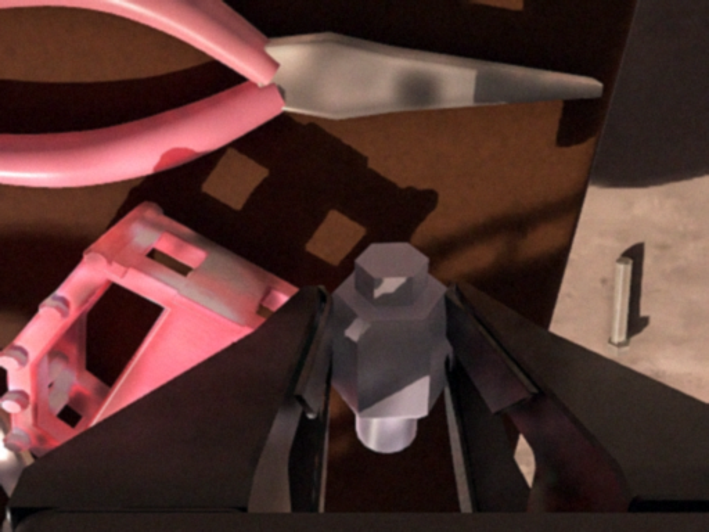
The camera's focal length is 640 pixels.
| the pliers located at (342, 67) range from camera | 14.0 cm. |
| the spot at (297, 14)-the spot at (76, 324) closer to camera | The spot at (297, 14). |
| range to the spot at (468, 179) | 16.4 cm. |
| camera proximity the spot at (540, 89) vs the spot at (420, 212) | The spot at (540, 89). |
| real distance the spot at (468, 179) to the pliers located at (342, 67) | 4.6 cm. |
